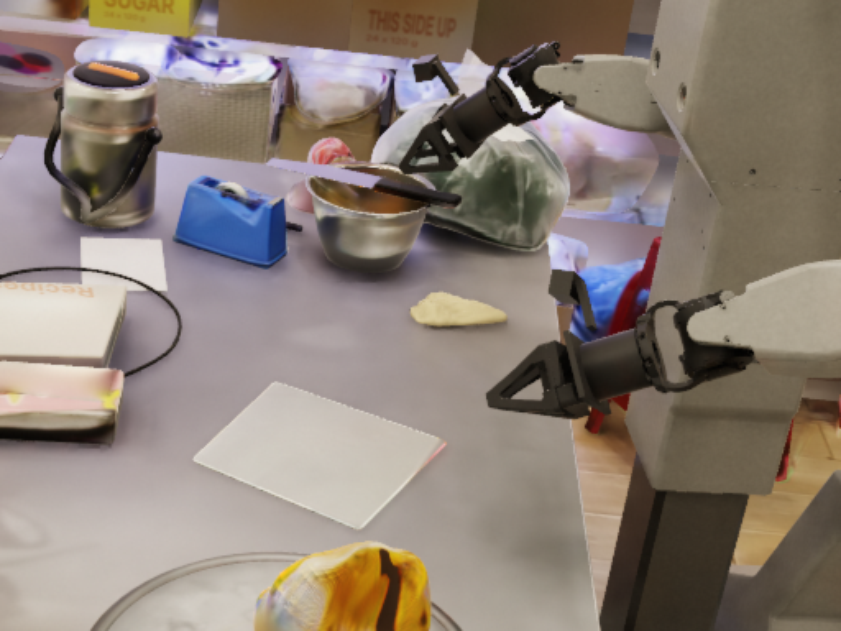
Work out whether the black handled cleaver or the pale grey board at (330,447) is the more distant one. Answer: the black handled cleaver
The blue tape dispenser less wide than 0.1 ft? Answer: nope
